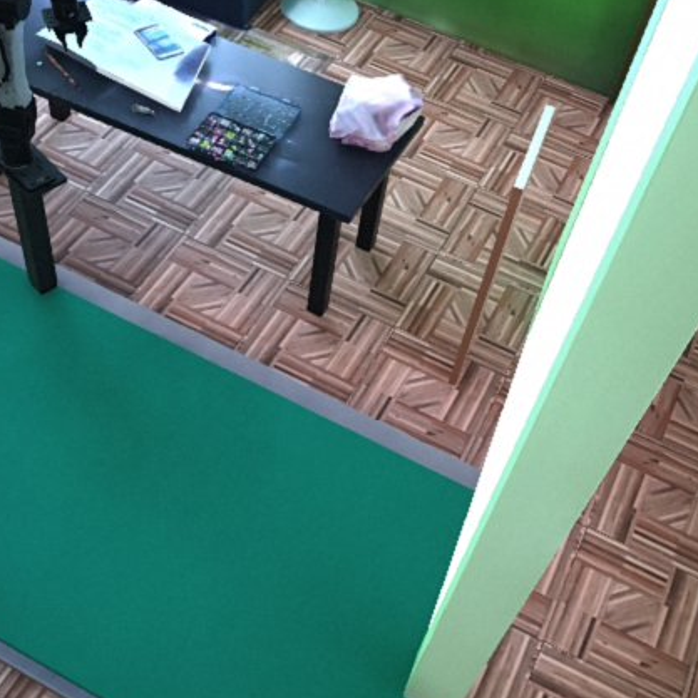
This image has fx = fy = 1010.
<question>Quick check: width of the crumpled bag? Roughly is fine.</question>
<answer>0.2 meters</answer>
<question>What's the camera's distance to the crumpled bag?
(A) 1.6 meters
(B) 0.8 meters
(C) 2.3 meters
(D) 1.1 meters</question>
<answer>C</answer>
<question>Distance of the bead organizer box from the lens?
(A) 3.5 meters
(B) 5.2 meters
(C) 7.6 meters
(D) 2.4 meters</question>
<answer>D</answer>
